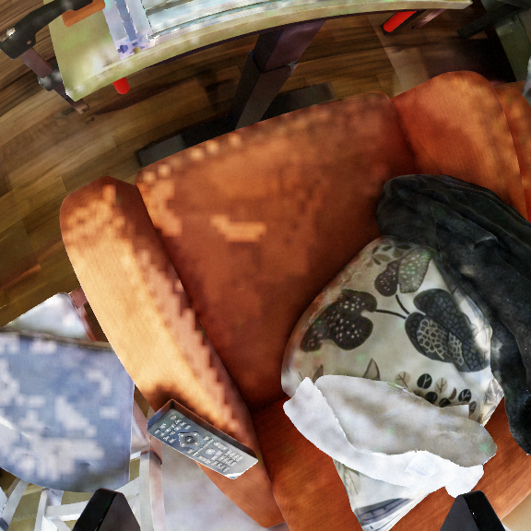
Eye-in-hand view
How far does the hand need to go straight ahead to be even with the white cloth at pixel [372, 428]? (Unit: inches) Leave out the unit.
9.4

distance from fingertips to the spot at [104, 299]? (Unit: inches) Leave out the unit.
13.1

Is the white cloth at pixel [372, 428] on the gripper's right or left side?
right

Say whether the spot at [131, 287] is less than 8 inches from the pincer tips.
Nope.

